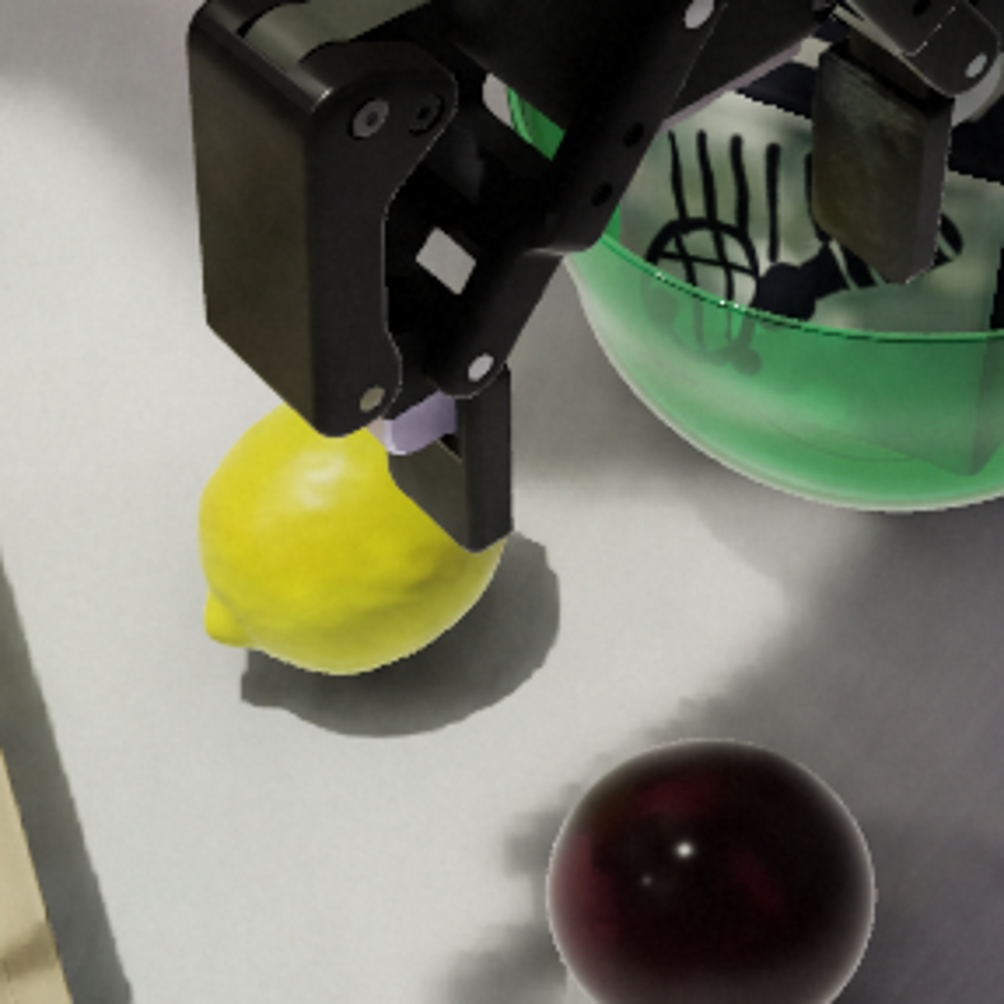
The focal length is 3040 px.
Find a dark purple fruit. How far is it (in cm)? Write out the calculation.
Position in the image: (760, 883)
Edges: (549, 871), (874, 871)
Apparent size = 874 − 549 = 325 px
Physical size ≈ 5.4 cm
Distance from the camera = focal length × physical size / apparent size = 3040 × 5.4 / 325 = 50.5 cm
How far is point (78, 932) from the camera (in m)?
0.55
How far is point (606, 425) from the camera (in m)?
0.62
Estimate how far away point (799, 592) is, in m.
0.59
